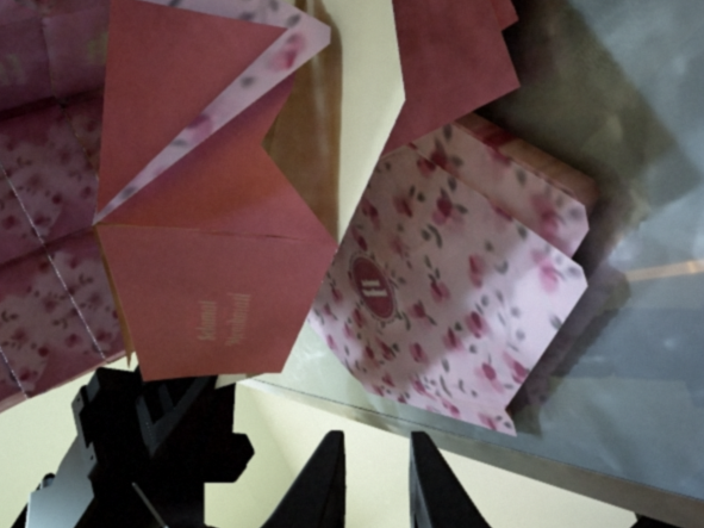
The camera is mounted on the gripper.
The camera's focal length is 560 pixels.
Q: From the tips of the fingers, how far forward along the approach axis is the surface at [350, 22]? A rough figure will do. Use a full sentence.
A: For the fingertips to be even with the surface at [350, 22], the arm must advance 0.09 m.
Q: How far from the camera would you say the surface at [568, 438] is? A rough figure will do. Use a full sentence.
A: The surface at [568, 438] lies at roughly 0.23 m from the camera.
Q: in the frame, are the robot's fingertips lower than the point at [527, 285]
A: Yes.
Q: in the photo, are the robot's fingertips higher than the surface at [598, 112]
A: No.
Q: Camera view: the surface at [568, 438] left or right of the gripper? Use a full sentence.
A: To center on the surface at [568, 438], the arm must translate right.
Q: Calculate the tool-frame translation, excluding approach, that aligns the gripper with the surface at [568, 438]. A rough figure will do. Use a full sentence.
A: The in-plane displacement from the gripper axis to the surface at [568, 438] amounts to 0.08 m to the right and 0.08 m down.
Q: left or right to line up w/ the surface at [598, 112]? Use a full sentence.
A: The lateral correction needed for the surface at [598, 112] is to the right.
